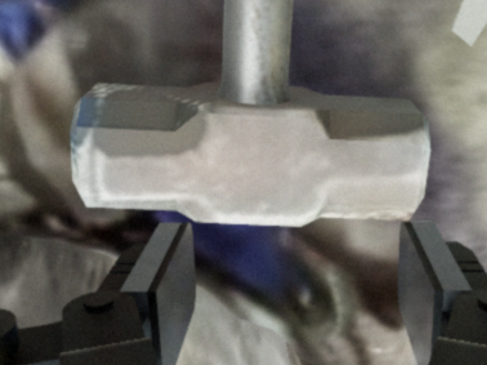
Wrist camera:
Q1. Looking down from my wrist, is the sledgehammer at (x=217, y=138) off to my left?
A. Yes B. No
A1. A

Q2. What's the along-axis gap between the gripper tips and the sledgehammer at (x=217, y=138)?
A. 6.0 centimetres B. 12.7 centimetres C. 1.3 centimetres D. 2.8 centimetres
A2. A

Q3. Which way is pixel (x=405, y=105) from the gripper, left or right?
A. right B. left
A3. A

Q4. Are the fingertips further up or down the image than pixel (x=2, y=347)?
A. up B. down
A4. A

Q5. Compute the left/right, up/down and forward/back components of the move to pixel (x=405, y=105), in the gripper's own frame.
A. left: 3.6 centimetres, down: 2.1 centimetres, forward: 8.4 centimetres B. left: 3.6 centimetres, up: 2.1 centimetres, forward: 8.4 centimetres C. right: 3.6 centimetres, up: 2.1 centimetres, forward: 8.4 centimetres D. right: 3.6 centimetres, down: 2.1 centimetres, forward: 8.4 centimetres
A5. C

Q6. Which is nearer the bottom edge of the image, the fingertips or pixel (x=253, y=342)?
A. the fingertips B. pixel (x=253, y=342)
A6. B

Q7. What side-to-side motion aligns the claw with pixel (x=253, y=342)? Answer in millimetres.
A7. Left: 16 millimetres.

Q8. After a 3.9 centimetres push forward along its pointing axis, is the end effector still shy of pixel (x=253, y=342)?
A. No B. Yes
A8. B

